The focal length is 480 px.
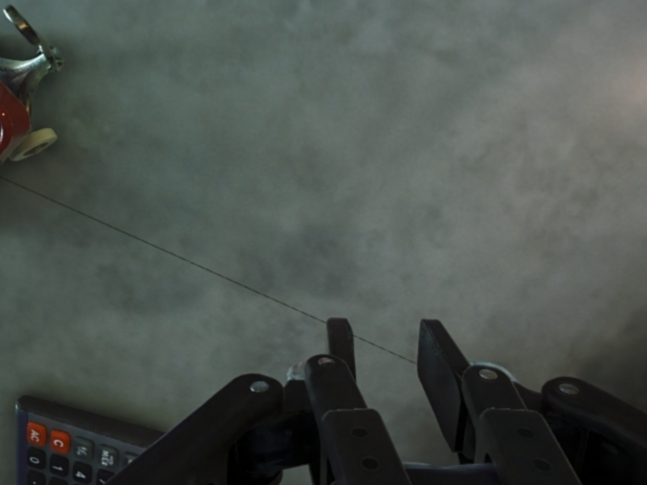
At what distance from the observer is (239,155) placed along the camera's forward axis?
20.9 centimetres

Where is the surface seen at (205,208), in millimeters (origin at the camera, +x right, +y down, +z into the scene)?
(-55, -16, 219)

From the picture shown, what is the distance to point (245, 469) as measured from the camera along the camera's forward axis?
0.117m

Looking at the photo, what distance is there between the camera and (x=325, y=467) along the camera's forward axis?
98mm

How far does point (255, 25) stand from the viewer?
0.620 feet

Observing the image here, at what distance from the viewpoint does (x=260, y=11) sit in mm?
187

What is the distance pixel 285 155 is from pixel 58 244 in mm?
123

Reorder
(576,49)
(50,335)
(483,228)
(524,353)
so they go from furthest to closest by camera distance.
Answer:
(50,335) → (524,353) → (483,228) → (576,49)

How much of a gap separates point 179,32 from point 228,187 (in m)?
0.067

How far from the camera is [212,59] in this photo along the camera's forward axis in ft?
0.641

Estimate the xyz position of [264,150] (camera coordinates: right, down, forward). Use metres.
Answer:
(-0.026, -0.040, 0.207)

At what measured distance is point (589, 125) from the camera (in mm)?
192

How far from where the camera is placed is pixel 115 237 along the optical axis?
0.751ft

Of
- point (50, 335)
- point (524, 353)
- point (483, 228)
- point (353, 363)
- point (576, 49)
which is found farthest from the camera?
point (50, 335)

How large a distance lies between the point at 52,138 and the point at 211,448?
0.548ft

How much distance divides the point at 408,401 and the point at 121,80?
8.04 inches

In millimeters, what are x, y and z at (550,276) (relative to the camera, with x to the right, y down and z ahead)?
(102, 15, 216)

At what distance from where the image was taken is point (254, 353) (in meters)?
0.246

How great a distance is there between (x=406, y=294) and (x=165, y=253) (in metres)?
0.117

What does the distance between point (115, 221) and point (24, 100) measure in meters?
0.063

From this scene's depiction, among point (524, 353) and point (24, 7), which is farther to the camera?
point (524, 353)

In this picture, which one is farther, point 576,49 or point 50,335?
point 50,335

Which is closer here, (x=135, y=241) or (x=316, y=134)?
(x=316, y=134)
